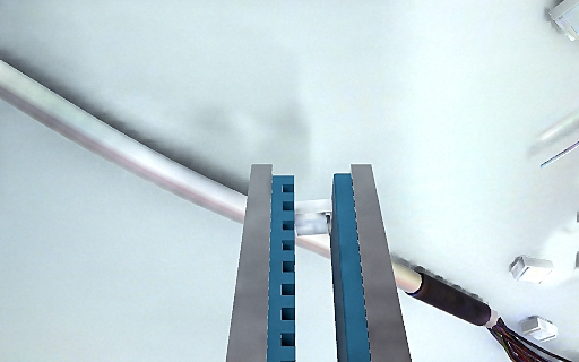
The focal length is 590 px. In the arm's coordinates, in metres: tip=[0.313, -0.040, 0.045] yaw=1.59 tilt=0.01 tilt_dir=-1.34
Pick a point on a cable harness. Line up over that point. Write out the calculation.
Cable harness: at (10, 92)
Where the gripper would land: (308, 118)
Offset right in the picture ≈ -0.054 m
Offset up in the picture ≈ 0.016 m
Picture right, in the arm's axes = (cos(yaw), sin(yaw)) = (cos(1.59), sin(1.59)) = (-0.019, 1.000)
Picture up, in the arm's axes = (-sin(yaw), cos(yaw)) = (-1.000, -0.019)
Move = offset right × picture right + offset up × picture up = -0.054 × (-0.019, 1.000) + 0.016 × (-1.000, -0.019) = (-0.015, -0.054) m
Goal = tip + move = (0.313, -0.040) + (-0.015, -0.054) = (0.298, -0.094) m
Length of the move = √((-0.015)² + (-0.054)²) = 0.056 m
Lined up before the move (within 0.02 m)? 0.056 ≥ 0.02, so no
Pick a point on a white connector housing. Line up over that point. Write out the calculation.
White connector housing: at (527, 267)
Where the gripper would land: (308, 118)
Offset right in the picture ≈ 0.058 m
Offset up in the picture ≈ -0.047 m
Picture right, in the arm's axes = (cos(yaw), sin(yaw)) = (cos(1.59), sin(1.59)) = (-0.019, 1.000)
Picture up, in the arm's axes = (-sin(yaw), cos(yaw)) = (-1.000, -0.019)
Move = offset right × picture right + offset up × picture up = 0.058 × (-0.019, 1.000) + (-0.047) × (-1.000, -0.019) = (0.046, 0.059) m
Goal = tip + move = (0.313, -0.040) + (0.046, 0.059) = (0.359, 0.019) m
Length of the move = √(0.046² + 0.059²) = 0.075 m
Lined up before the move (within 0.02 m)? 0.075 ≥ 0.02, so no
